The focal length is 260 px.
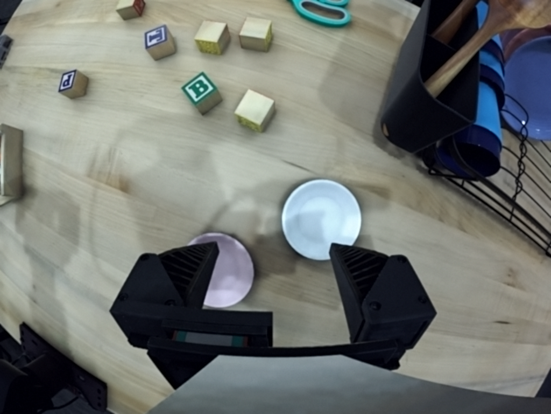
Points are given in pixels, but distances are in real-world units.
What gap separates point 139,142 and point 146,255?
17.2cm

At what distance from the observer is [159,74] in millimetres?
269

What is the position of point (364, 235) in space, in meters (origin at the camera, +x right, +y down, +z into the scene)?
(0.096, 0.031, 0.268)

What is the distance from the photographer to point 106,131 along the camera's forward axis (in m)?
0.27

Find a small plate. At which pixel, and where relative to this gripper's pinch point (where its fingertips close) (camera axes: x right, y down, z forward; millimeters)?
(315, 229), offset (41, -4, 56)

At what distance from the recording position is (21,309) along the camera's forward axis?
0.868 ft

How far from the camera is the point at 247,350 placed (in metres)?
0.09

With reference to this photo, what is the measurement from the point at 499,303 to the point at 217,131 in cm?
46.1

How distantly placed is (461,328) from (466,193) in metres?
0.18

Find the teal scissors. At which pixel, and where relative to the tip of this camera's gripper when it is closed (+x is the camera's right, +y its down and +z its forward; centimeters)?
[324, 4], offset (6.4, -28.9, 5.7)

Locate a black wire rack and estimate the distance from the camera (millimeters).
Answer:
[508,199], 172 millimeters

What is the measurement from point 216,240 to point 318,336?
157 mm

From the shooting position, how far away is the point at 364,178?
26.9 cm

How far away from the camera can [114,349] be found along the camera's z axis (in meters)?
0.27

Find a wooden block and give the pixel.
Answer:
(163,42)

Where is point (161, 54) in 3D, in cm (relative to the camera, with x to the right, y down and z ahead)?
(-14.0, -18.8, 26.1)

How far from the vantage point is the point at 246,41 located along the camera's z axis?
252 mm

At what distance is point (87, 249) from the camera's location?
266mm
